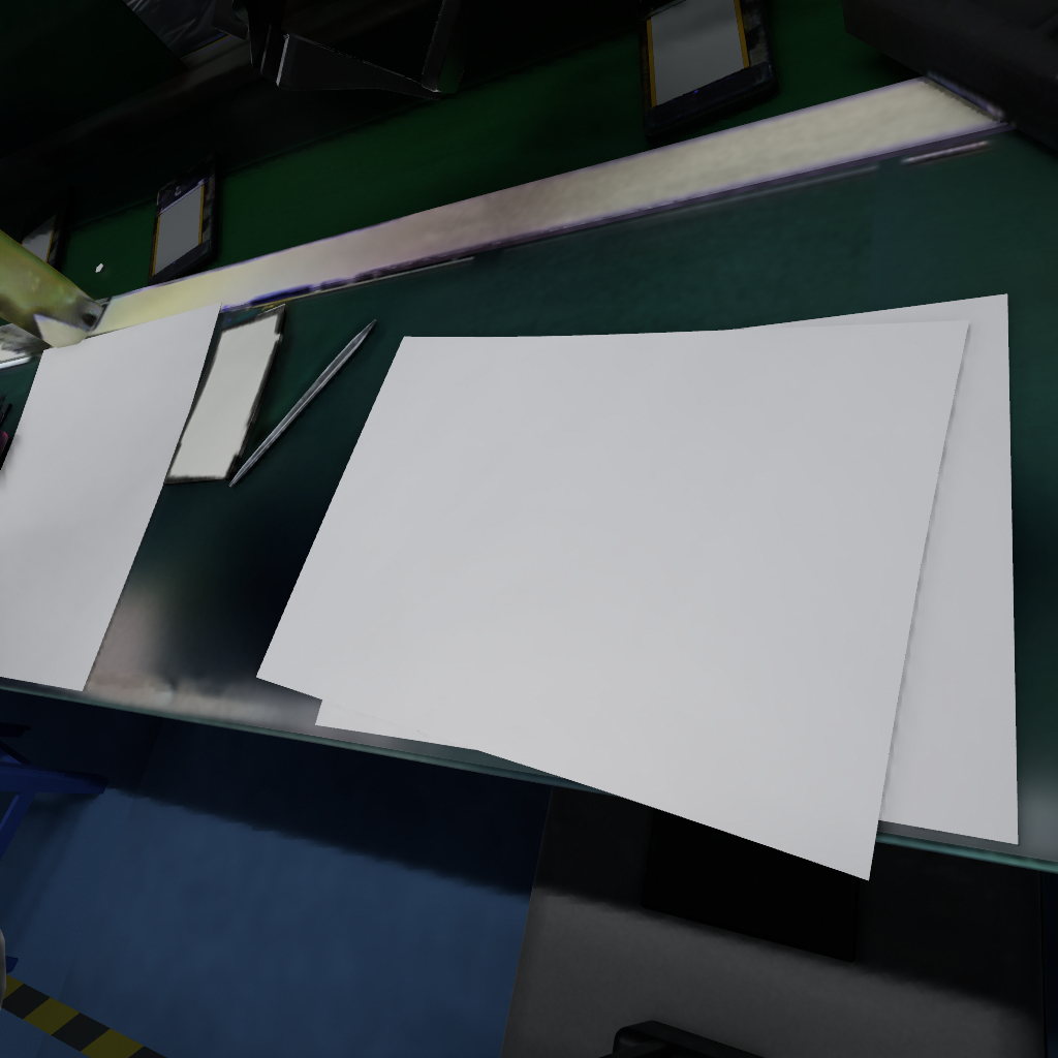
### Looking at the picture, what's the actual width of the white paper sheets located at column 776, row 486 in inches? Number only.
8.2

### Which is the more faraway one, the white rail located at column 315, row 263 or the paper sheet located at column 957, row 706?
white rail

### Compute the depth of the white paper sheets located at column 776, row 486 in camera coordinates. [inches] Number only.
12.2

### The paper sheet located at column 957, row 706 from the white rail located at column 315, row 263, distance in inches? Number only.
18.8

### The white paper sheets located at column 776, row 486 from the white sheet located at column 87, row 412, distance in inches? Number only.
21.4

